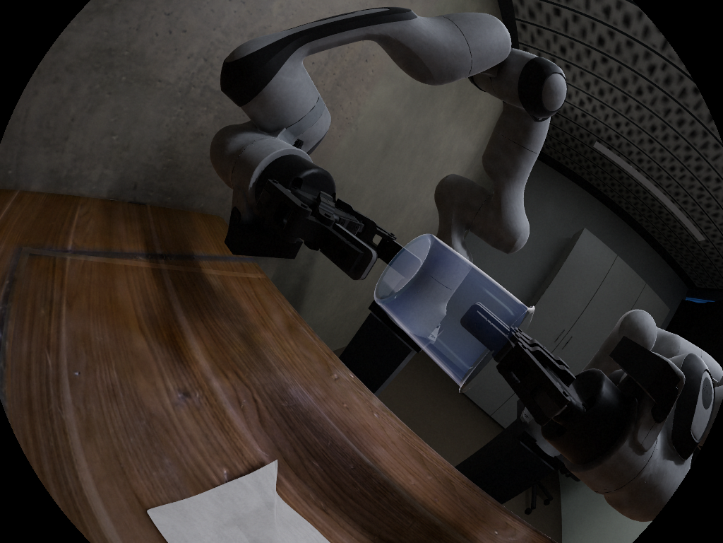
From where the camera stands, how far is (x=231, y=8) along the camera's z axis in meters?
0.306

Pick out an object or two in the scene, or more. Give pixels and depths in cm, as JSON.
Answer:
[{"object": "translucent cup", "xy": [479, 307], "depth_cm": 14.4}]

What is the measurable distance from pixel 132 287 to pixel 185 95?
1.346ft

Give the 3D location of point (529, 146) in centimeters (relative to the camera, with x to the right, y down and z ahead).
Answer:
(32.4, -24.1, 39.7)

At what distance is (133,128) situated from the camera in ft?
1.112

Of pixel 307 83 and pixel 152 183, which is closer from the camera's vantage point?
pixel 307 83

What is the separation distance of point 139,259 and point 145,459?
319mm

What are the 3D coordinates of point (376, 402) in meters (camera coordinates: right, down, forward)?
(0.024, 0.204, 0.376)

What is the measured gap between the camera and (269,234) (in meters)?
0.275

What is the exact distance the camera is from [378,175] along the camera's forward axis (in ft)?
3.414

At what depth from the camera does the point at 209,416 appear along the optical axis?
0.213 meters

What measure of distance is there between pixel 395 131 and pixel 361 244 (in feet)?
3.123

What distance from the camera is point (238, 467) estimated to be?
0.184 meters

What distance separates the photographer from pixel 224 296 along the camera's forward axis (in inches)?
15.51

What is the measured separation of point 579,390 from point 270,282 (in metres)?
0.520

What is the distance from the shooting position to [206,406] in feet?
0.728

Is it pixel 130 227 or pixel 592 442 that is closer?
pixel 592 442

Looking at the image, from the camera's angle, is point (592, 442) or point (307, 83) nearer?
point (592, 442)
